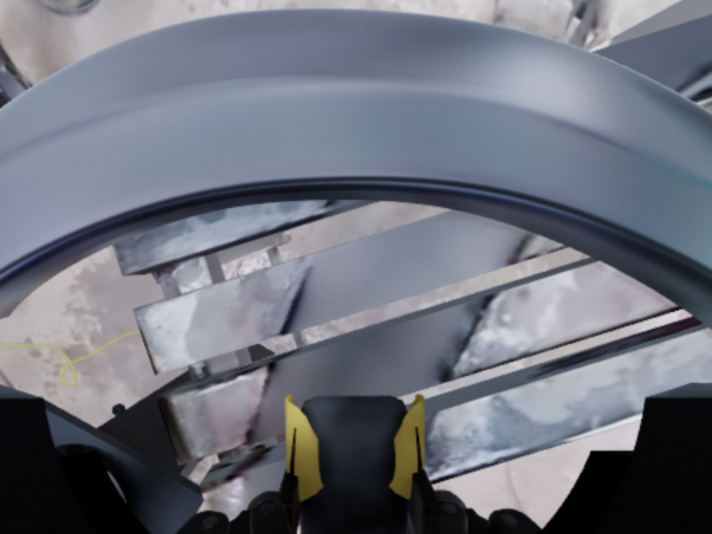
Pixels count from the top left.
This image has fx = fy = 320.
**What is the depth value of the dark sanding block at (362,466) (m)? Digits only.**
0.134

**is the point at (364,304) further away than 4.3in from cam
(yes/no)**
Yes.

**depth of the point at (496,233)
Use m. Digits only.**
0.241

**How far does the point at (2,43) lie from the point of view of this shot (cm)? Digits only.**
80.5

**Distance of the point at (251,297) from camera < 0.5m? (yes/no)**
Yes.

